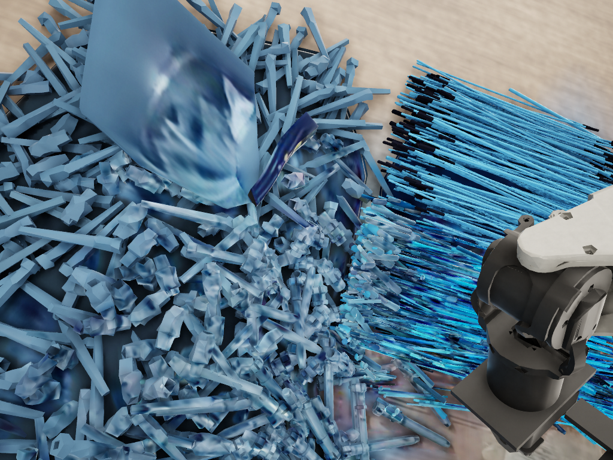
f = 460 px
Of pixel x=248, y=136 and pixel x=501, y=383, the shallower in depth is pixel x=501, y=383.
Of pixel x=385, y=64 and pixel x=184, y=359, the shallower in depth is pixel x=184, y=359.
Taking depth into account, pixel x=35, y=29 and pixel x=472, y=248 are 59.0 cm apart.
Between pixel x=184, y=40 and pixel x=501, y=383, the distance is 50.5 cm.
